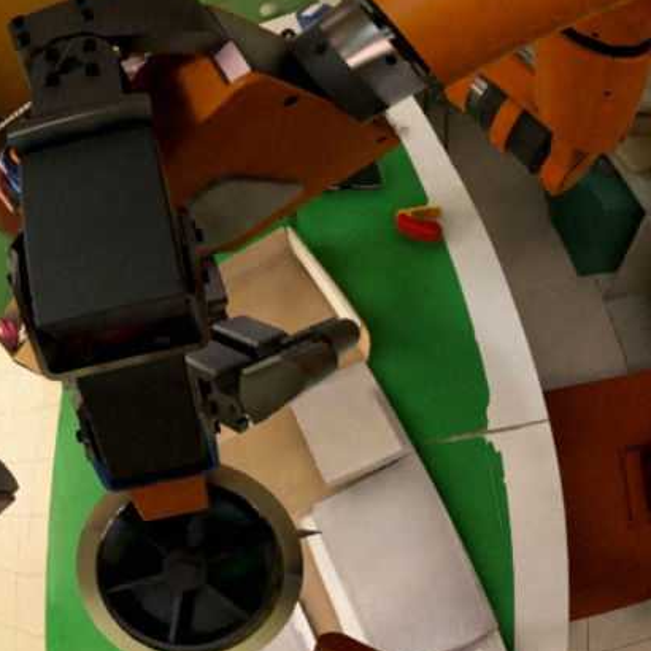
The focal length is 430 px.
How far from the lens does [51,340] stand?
0.090 meters

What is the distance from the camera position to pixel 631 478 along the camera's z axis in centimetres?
84.9

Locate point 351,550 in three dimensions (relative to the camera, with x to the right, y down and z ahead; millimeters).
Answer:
(33, 208, 362)

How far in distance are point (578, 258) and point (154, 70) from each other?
167.3 centimetres

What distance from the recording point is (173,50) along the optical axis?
93 mm

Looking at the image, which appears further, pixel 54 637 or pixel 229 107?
pixel 54 637

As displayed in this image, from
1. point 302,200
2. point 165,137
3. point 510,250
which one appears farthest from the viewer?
point 510,250

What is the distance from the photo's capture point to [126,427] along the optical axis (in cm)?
9.7

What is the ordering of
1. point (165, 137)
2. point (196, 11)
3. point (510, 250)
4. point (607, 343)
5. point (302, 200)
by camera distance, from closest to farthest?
point (196, 11) → point (165, 137) → point (302, 200) → point (607, 343) → point (510, 250)

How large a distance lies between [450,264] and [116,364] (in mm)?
469

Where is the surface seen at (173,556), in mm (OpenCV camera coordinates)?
(-55, 88, 137)

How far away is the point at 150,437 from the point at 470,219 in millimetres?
516

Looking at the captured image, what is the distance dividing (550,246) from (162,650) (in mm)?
1806

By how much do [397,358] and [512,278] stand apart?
1276 millimetres

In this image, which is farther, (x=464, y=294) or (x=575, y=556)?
(x=575, y=556)

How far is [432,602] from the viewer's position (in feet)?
1.066

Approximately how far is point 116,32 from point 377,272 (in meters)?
0.454

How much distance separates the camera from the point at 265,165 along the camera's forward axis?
0.509 feet

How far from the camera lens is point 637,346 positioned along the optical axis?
1289mm

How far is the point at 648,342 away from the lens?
1285 mm

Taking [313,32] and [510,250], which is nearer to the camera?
[313,32]

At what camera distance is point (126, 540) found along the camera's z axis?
0.141m

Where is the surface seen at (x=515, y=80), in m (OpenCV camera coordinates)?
(0.174, -0.212, 0.308)
